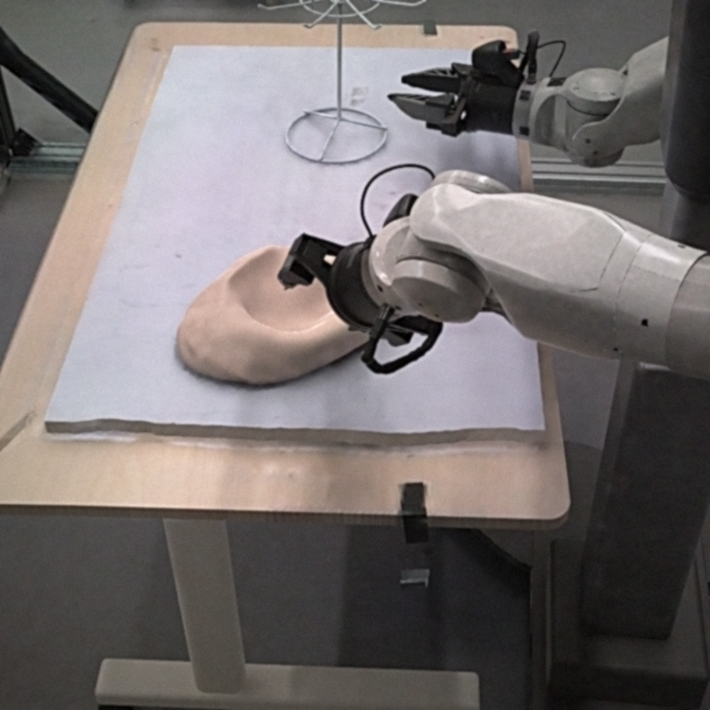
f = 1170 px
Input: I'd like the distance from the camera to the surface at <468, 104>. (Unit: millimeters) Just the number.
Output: 1418
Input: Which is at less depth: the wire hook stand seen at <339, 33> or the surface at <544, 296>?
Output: surface at <544, 296>
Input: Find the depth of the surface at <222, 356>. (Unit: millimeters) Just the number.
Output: 1209
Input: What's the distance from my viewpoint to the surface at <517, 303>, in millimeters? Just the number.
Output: 821
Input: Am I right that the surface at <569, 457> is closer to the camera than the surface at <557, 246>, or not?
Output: No.
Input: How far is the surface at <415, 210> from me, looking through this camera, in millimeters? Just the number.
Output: 863
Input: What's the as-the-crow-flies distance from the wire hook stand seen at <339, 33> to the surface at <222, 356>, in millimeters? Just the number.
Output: 489
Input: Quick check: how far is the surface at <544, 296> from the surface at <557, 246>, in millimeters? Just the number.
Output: 35
